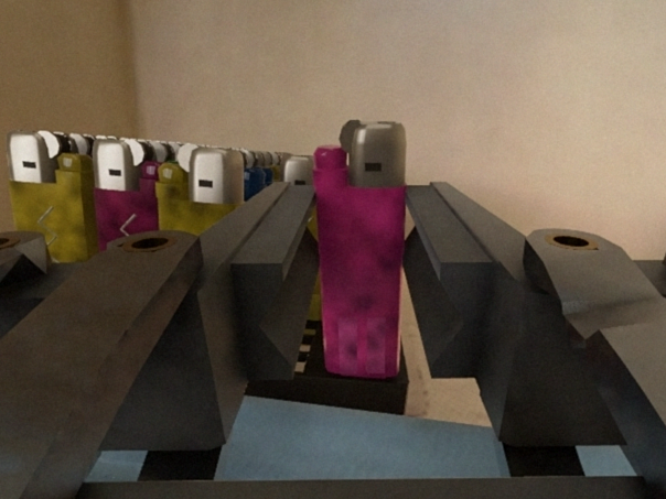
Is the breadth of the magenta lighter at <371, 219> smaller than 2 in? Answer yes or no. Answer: Yes
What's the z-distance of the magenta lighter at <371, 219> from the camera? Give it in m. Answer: 0.102 m
